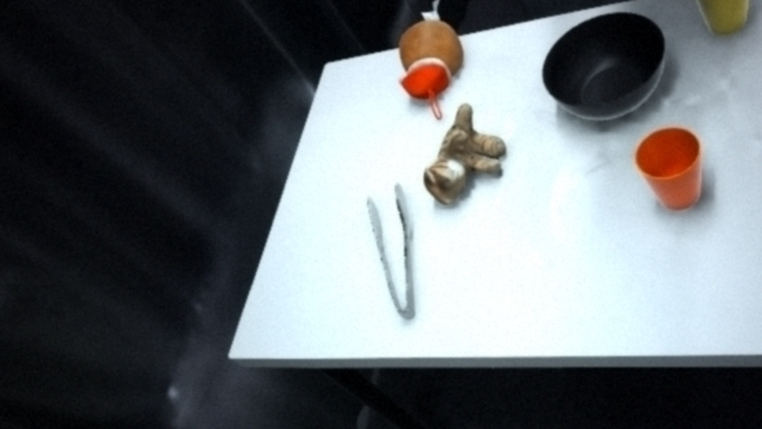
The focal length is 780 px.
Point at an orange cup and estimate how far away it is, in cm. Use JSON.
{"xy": [669, 167], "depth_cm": 99.3}
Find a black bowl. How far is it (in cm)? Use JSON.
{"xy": [612, 70], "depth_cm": 114.3}
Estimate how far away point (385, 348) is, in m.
1.067
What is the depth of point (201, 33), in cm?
147.6
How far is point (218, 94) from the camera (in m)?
1.513
